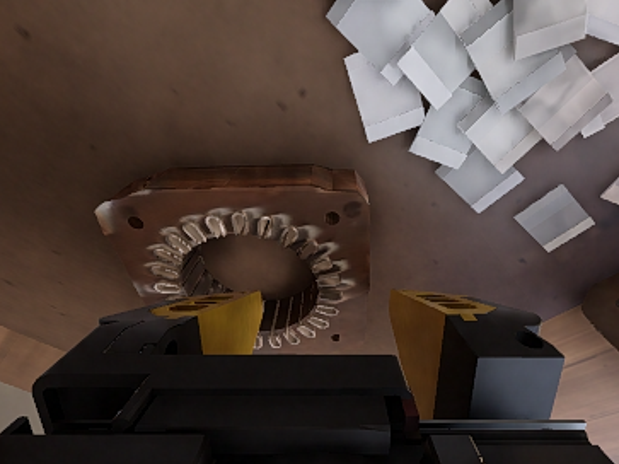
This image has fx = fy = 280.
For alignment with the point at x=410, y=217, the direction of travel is right.
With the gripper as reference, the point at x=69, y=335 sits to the left.
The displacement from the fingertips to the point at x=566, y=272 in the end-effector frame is 145 mm to the right, 3 mm up and 32 mm forward.
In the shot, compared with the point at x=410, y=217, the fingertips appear lower.
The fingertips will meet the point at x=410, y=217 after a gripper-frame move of 45 mm to the right, 39 mm up and 22 mm forward.
